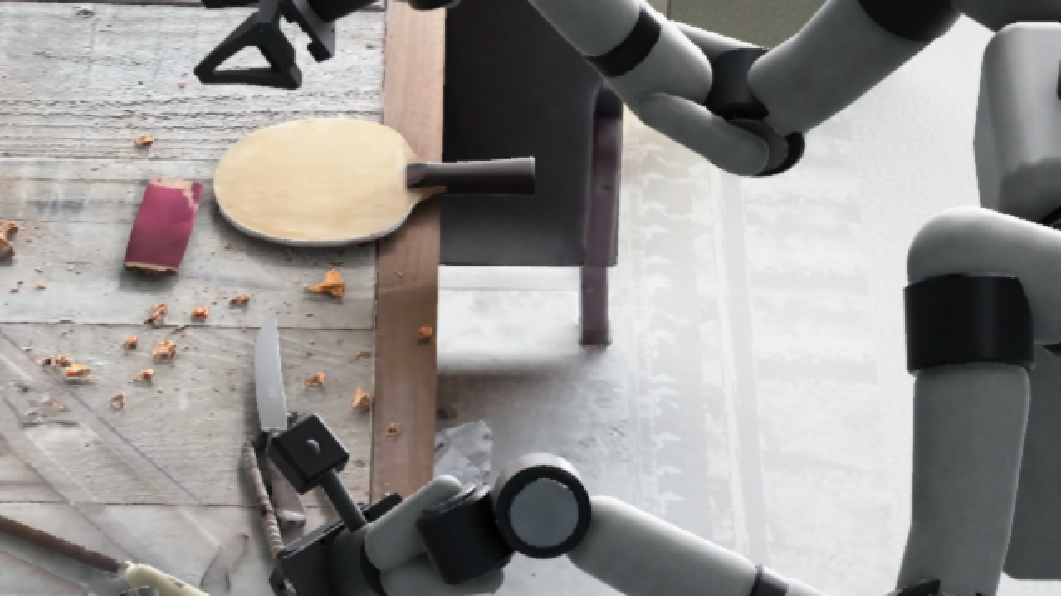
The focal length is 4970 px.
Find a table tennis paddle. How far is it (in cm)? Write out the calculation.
Pixel: (298, 175)
Endpoints: (212, 182), (534, 182)
Size in pixels = 534 - 212 = 322 px
True size ≈ 25.6 cm
Depth = focal length * true size / size in pixels = 4970 * 25.6 / 322 = 395.1 cm
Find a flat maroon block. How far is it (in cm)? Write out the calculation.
Pixel: (160, 214)
Endpoints: (136, 219), (190, 234)
Size in pixels = sqrt((190 - 136)^2 + (234 - 219)^2) = 56 px
True size ≈ 4.6 cm
Depth = focal length * true size / size in pixels = 4970 * 4.6 / 56 = 408.2 cm
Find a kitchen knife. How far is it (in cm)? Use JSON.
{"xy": [263, 376], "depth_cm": 377.5}
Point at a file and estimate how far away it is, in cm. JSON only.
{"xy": [135, 576], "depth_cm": 361.2}
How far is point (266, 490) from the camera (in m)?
3.705
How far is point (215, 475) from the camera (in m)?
3.716
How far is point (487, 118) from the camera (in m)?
5.036
